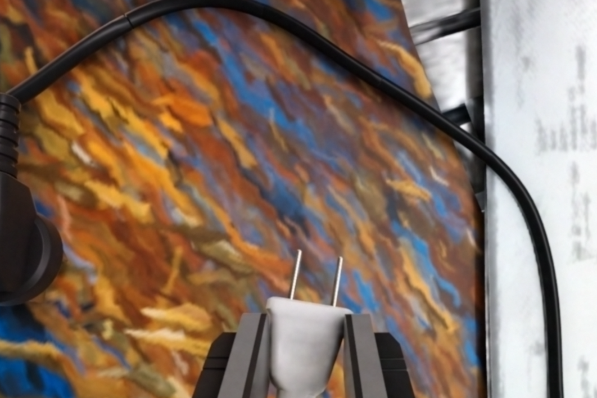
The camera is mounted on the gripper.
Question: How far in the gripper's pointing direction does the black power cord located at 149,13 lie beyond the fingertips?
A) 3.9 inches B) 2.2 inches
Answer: A) 3.9 inches

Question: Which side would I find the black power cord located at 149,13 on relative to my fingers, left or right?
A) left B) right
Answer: A) left

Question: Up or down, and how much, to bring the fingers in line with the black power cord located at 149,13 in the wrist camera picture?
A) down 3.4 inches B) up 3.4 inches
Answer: B) up 3.4 inches

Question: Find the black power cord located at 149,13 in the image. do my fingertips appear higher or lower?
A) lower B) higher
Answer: A) lower

